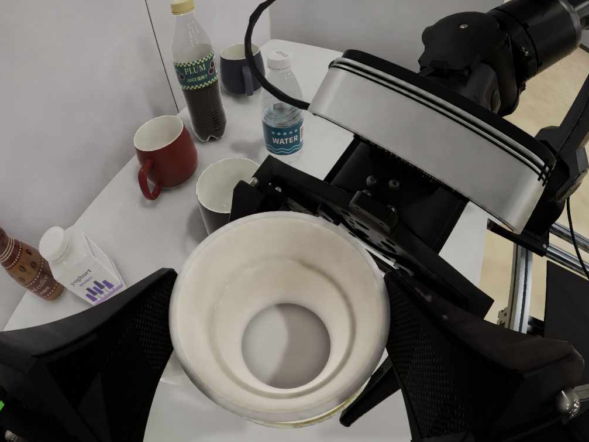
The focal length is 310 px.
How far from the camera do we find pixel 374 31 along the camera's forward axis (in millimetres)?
634

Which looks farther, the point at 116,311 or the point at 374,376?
the point at 374,376

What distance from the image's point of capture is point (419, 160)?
7.4 cm

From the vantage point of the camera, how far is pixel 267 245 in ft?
0.405

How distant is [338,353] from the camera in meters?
0.124

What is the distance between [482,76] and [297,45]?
2.280 ft

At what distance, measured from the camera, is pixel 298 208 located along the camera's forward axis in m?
0.167

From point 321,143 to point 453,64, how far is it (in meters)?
0.363

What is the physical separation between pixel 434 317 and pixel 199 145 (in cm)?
49.9

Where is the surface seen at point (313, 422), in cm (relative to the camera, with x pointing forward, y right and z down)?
(10.5, 0.8, 8.1)

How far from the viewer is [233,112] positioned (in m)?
0.546

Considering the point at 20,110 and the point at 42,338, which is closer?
the point at 42,338

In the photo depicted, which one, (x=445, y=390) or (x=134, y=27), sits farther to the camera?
(x=134, y=27)

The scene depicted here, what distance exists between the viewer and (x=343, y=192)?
0.140m

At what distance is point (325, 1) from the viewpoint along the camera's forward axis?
0.618 meters

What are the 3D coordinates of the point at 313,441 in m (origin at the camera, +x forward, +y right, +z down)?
(0.262, 0.020, 0.231)

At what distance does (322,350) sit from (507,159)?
130mm
